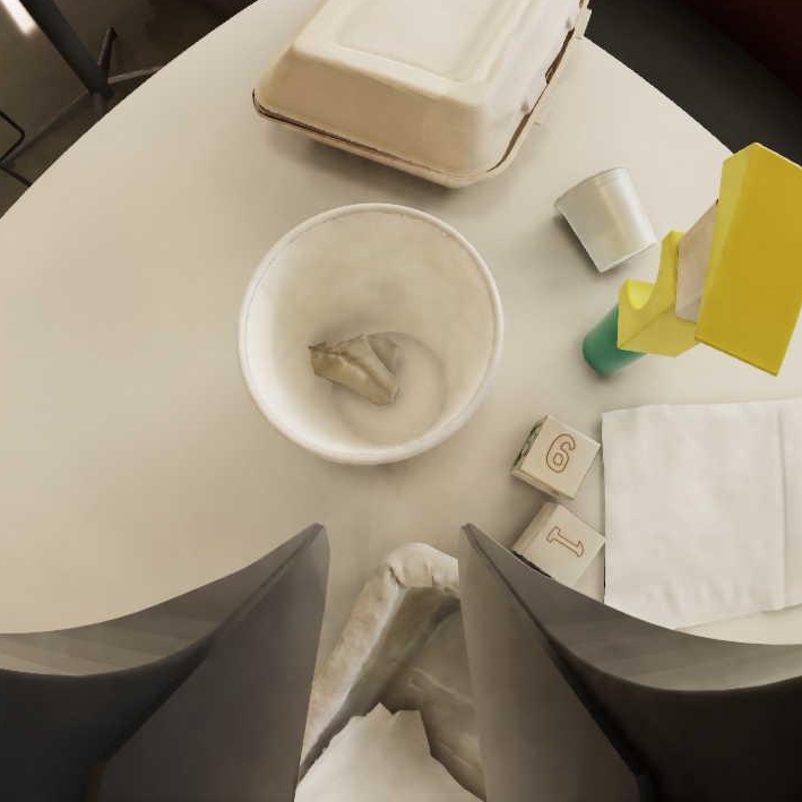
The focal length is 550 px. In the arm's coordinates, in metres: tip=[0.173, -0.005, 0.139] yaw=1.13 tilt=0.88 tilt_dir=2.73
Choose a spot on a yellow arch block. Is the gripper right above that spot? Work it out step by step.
Yellow arch block: pixel (648, 318)
Going straight down, the gripper lands at: (410, 510)
Offset right in the image: about 0.092 m
Offset up in the image: about 0.071 m
Image right, in the arm's axes = (cos(yaw), sin(yaw)) = (cos(1.13), sin(1.13)) = (0.427, 0.904)
Image up, in the arm's axes = (-sin(yaw), cos(yaw)) = (-0.904, 0.427)
Move = offset right * image right + offset up * image up = 0.092 * (0.427, 0.904) + 0.071 * (-0.904, 0.427) = (-0.025, 0.113) m
New position = tip + move = (0.173, -0.005) + (-0.025, 0.113) = (0.148, 0.108) m
Length of the move = sqrt((-0.025)^2 + 0.113^2) = 0.116 m
Lined up (within 0.02 m)? 0.116 >= 0.02, so no
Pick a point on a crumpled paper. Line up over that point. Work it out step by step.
Crumpled paper: pixel (378, 385)
Going straight down, the gripper lands at: (410, 510)
Offset right in the image: about -0.015 m
Offset up in the image: about 0.062 m
Image right, in the arm's axes = (cos(yaw), sin(yaw)) = (cos(1.13), sin(1.13)) = (0.427, 0.904)
Image up, in the arm's axes = (-sin(yaw), cos(yaw)) = (-0.904, 0.427)
Move = offset right * image right + offset up * image up = -0.015 * (0.427, 0.904) + 0.062 * (-0.904, 0.427) = (-0.062, 0.013) m
New position = tip + move = (0.173, -0.005) + (-0.062, 0.013) = (0.111, 0.008) m
Length of the move = sqrt((-0.062)^2 + 0.013^2) = 0.063 m
Lined up before the move (within 0.02 m)? 0.063 >= 0.02, so no
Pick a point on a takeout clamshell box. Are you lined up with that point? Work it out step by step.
Takeout clamshell box: pixel (489, 50)
Going straight down, the gripper lands at: (410, 510)
Offset right in the image: about 0.043 m
Offset up in the image: about 0.220 m
Image right, in the arm's axes = (cos(yaw), sin(yaw)) = (cos(1.13), sin(1.13)) = (0.427, 0.904)
Image up, in the arm's axes = (-sin(yaw), cos(yaw)) = (-0.904, 0.427)
Move = offset right * image right + offset up * image up = 0.043 * (0.427, 0.904) + 0.220 * (-0.904, 0.427) = (-0.181, 0.133) m
New position = tip + move = (0.173, -0.005) + (-0.181, 0.133) = (-0.008, 0.128) m
Length of the move = sqrt((-0.181)^2 + 0.133^2) = 0.225 m
Lined up (within 0.02 m)? 0.225 >= 0.02, so no
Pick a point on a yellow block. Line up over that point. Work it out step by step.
Yellow block: pixel (793, 199)
Going straight down, the gripper lands at: (410, 510)
Offset right in the image: about 0.111 m
Offset up in the image: about 0.083 m
Image right, in the arm's axes = (cos(yaw), sin(yaw)) = (cos(1.13), sin(1.13)) = (0.427, 0.904)
Image up, in the arm's axes = (-sin(yaw), cos(yaw)) = (-0.904, 0.427)
Move = offset right * image right + offset up * image up = 0.111 * (0.427, 0.904) + 0.083 * (-0.904, 0.427) = (-0.028, 0.136) m
New position = tip + move = (0.173, -0.005) + (-0.028, 0.136) = (0.145, 0.131) m
Length of the move = sqrt((-0.028)^2 + 0.136^2) = 0.139 m
Lined up before the move (within 0.02 m)? 0.139 >= 0.02, so no
